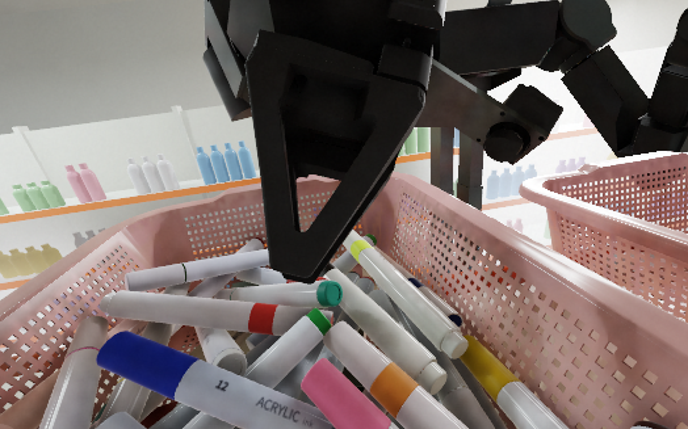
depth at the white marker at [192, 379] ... 92 millimetres
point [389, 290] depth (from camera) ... 157 millimetres
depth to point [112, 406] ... 108 millimetres
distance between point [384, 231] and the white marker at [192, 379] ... 200 millimetres
